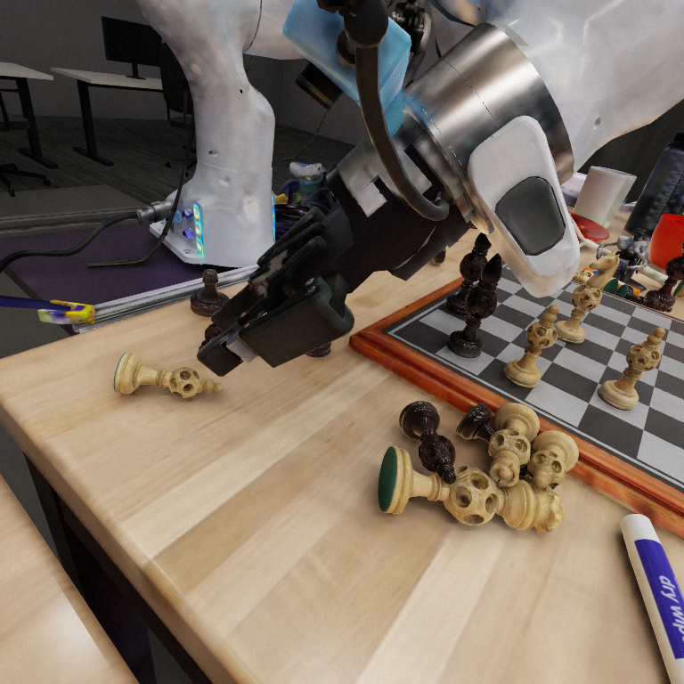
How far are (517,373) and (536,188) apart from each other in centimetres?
19.0

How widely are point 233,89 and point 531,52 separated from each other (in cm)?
46.7

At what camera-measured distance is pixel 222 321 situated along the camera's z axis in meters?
0.298

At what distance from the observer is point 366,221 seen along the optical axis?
212 millimetres

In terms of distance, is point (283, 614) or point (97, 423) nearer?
point (283, 614)

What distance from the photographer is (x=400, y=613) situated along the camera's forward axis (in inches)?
7.94

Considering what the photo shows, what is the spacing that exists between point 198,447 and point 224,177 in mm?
459

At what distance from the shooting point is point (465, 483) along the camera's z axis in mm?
236

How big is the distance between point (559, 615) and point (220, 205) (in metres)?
0.603

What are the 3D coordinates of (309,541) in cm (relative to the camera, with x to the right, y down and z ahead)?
(-1.7, 10.5, 22.5)

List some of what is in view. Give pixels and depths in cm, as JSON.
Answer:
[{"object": "white cup", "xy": [601, 210], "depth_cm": 93.9}]

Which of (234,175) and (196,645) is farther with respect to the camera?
(234,175)

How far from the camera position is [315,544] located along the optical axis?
224mm

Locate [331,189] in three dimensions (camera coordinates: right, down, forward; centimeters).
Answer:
(-0.5, -7.9, 22.2)

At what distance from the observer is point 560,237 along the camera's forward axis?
0.180 m

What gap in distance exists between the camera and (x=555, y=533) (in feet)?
0.832

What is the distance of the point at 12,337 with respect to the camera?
1777 millimetres

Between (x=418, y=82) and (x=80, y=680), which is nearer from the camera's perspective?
(x=80, y=680)
